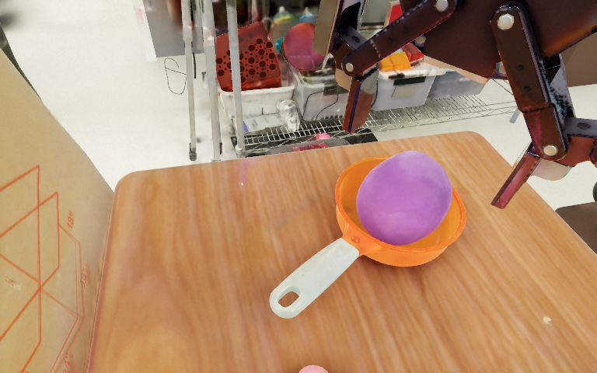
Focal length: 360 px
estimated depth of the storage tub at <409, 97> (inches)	58.0
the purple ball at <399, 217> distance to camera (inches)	8.6
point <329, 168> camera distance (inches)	12.3
